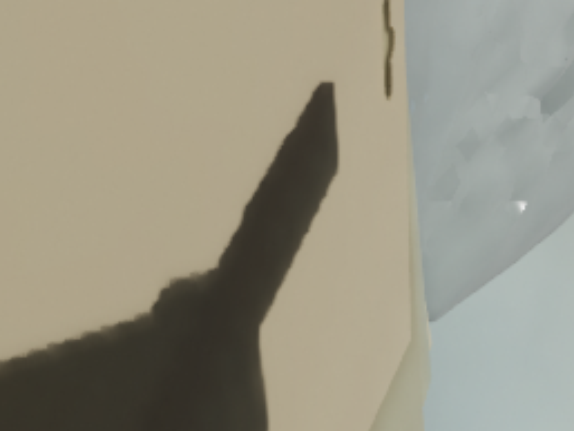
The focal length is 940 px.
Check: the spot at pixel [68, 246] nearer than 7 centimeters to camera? No.
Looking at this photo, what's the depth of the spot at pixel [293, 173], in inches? 6.9
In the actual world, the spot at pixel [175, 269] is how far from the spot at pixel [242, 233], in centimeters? 2.2
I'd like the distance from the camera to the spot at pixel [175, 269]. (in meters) 0.136
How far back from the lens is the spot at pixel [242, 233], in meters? 0.156
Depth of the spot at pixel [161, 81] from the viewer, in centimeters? 12.6
